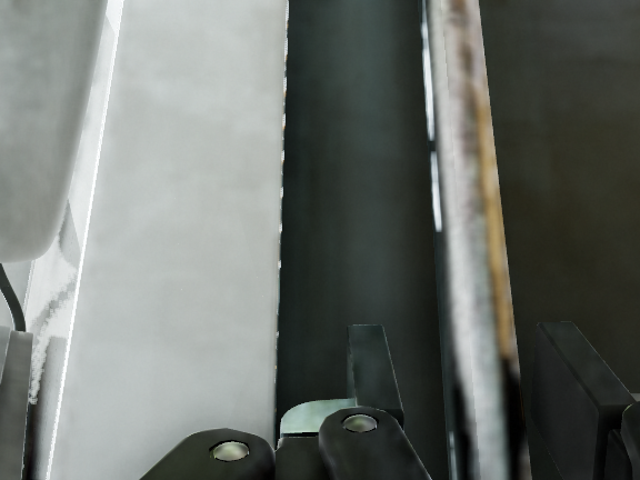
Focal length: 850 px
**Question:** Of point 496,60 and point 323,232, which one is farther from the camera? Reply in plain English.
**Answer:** Probably point 496,60.

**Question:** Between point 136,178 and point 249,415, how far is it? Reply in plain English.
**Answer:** Roughly 2.0 in.

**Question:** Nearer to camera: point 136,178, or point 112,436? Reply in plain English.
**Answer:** Point 112,436 sits closer.

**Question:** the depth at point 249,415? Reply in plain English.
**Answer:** About 6.1 in.

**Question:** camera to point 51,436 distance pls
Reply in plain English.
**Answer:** Looks like 5.7 in.

